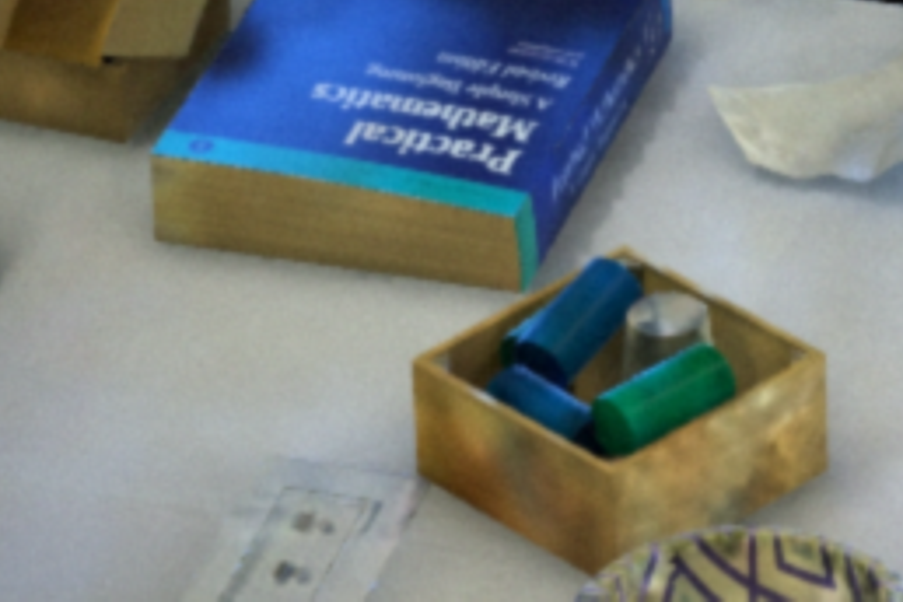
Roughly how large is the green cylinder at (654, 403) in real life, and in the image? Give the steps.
Physical span ≈ 6.6 cm
Opposite edges: (595, 436), (727, 365)
Apparent span = √((727 - 595)² + (436 - 365)²) = 150 px
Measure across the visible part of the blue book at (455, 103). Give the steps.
Physical span ≈ 19.9 cm
Opposite edges: (206, 68), (619, 127)
Apparent span = √((619 - 206)² + (127 - 68)²) = 417 px
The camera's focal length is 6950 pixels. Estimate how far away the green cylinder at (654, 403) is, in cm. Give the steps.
Depth = focal length × physical span / apparent span = 6950 × 6.6 / 150 = 305.8 cm
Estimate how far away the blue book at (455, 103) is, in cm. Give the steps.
Depth = focal length × physical span / apparent span = 6950 × 19.9 / 417 = 331.7 cm
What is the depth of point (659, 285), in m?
3.136
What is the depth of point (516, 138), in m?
3.268
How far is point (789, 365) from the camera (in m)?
3.086
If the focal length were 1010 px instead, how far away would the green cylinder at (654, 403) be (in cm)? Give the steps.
Depth = focal length × physical span / apparent span = 1010 × 6.6 / 150 = 44.4 cm
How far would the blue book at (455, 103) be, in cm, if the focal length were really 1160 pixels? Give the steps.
Depth = focal length × physical span / apparent span = 1160 × 19.9 / 417 = 55.4 cm
